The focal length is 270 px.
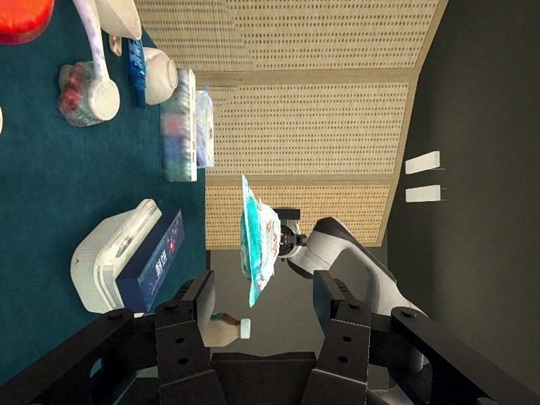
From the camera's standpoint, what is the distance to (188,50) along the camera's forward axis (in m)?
1.168

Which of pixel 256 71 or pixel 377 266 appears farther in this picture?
pixel 256 71

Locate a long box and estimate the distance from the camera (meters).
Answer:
[183, 160], 0.654 meters

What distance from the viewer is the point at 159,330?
0.081 metres

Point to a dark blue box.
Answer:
(162, 249)

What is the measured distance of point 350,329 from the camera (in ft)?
0.270

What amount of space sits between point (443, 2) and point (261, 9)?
71.1cm

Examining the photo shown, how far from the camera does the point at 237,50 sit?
3.845ft

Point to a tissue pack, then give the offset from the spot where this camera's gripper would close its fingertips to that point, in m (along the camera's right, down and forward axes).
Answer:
(206, 135), offset (-0.166, -0.227, 0.568)

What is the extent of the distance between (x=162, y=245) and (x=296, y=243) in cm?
26.6

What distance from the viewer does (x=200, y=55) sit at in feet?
3.880

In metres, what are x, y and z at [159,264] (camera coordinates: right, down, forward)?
(-0.155, 0.088, 0.379)

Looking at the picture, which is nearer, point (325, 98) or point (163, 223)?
point (163, 223)

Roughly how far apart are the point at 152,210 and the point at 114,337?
1.174 ft

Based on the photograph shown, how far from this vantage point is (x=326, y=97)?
4.227 feet

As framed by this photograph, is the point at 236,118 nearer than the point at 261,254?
No

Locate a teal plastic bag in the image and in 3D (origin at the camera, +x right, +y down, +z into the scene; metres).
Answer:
(252, 233), at (-0.024, 0.042, 0.373)

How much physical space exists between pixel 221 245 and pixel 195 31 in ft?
3.640

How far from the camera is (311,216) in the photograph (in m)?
1.555

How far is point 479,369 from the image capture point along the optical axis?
0.073m

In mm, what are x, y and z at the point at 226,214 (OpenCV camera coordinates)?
(-252, 71, 1538)

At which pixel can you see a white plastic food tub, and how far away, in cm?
[90, 299], 36.1 cm
